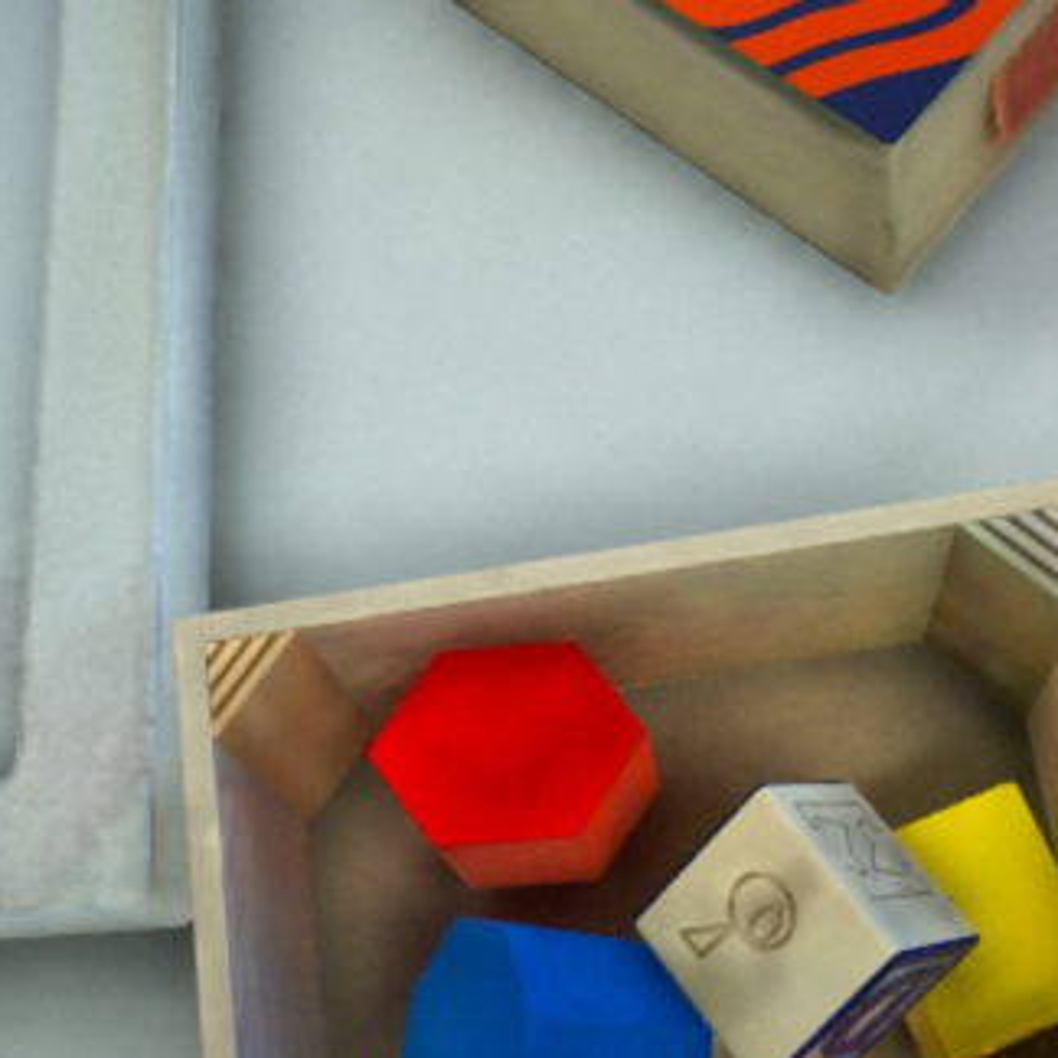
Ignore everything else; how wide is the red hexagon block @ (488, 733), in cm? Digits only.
4
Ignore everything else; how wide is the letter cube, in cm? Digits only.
4
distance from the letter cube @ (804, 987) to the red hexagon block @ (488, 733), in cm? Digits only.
6
